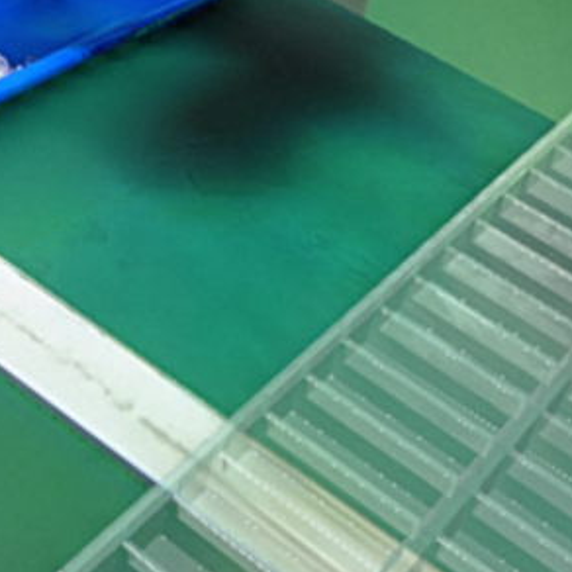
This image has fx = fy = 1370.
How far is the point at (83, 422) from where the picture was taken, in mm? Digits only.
651
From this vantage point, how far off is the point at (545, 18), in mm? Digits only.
2402
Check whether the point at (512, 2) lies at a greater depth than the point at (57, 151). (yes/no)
Yes.
